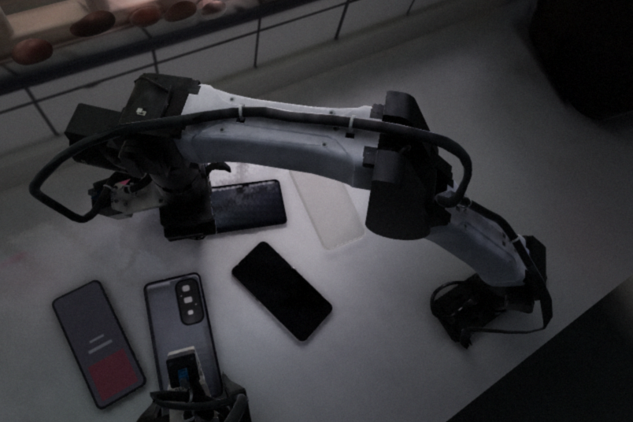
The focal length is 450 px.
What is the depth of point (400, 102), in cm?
39.3
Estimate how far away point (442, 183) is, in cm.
47.2
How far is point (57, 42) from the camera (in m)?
0.515
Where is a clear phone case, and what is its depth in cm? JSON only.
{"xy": [329, 227], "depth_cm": 70.6}
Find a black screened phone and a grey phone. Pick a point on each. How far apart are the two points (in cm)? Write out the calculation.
Black screened phone: at (286, 301), depth ~ 64.8 cm
Grey phone: at (100, 327), depth ~ 59.3 cm
Difference across the image ~ 24.2 cm
Depth difference = 64.8 - 59.3 = 5.5 cm
Total distance = sqrt(difference across the image**2 + depth difference**2) = sqrt(24.2**2 + 5.5**2) = 24.8 cm
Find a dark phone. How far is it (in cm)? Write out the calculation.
Position in the image: (249, 197)
Edges: (245, 182), (251, 229)
Size in the image = sqrt((251 - 245)**2 + (229 - 182)**2) = 47 px
Actual size ~ 7.5 cm
Distance = focal length * actual size / size in the image = 450 * 7.5 / 47 = 71.8 cm
